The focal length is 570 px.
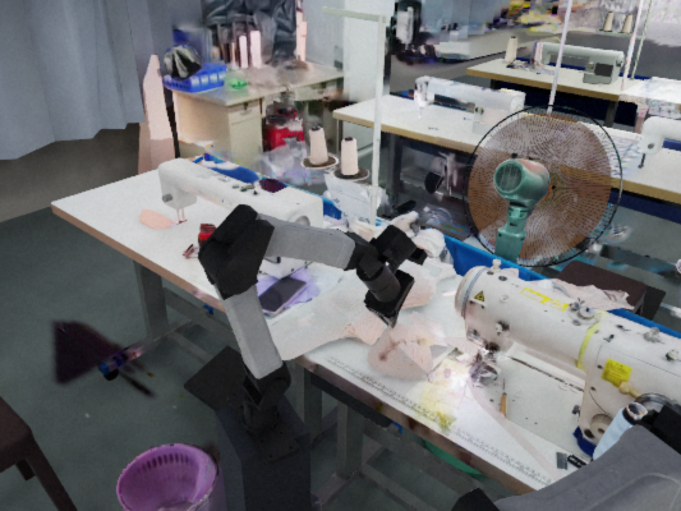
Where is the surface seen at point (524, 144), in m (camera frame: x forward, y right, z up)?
(1.734, 0.560, 0.337)

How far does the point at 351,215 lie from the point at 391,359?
24.80 inches

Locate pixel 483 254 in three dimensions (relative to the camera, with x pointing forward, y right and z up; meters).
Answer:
(1.728, 0.434, 0.002)

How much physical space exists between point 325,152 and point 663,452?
1399mm

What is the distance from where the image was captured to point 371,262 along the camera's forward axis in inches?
40.63

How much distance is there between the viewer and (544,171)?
1.671 meters

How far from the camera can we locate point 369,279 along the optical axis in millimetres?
1074

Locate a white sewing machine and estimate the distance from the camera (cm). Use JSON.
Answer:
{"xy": [539, 323], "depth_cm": 103.7}

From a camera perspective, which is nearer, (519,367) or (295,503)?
(295,503)

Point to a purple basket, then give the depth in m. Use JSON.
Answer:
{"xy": [156, 480], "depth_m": 1.756}

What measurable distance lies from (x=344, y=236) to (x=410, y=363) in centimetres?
36.9

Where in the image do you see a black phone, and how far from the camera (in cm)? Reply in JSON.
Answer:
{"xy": [288, 293], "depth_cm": 148.3}

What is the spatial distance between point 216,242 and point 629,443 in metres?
0.640

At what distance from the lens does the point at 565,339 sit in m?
1.010

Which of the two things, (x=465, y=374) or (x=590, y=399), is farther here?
(x=465, y=374)

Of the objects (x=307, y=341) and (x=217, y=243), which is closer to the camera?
(x=217, y=243)

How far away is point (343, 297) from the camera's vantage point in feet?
4.588

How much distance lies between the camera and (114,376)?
2.324m

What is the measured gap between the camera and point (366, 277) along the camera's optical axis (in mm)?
1078

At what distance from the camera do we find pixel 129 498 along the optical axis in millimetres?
1651
